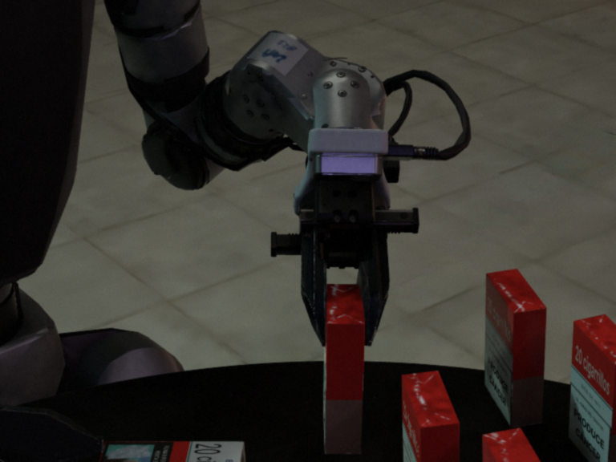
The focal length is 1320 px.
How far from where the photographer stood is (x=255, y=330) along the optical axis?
7.851 feet

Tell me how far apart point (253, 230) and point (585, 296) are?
0.692 metres

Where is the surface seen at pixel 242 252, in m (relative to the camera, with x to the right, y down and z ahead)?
(-0.131, 0.043, 2.646)

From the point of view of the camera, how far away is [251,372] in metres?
0.967

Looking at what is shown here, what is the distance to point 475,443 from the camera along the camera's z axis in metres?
0.878

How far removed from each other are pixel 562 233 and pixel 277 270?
0.595 m

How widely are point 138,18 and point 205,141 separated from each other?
0.344 feet

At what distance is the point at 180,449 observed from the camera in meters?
0.847

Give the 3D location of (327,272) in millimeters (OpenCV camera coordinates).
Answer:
(38, 81, 2570)

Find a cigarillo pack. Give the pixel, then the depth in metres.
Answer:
(346, 440), 0.813 metres

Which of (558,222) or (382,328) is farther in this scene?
(558,222)

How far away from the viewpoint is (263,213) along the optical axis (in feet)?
9.152

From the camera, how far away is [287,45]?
90.0 centimetres

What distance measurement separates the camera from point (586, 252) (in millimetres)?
2620

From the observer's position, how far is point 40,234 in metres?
0.956

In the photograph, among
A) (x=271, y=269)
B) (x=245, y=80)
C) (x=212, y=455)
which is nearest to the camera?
(x=212, y=455)

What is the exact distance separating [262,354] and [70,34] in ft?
4.918

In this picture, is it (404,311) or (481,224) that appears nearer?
(404,311)
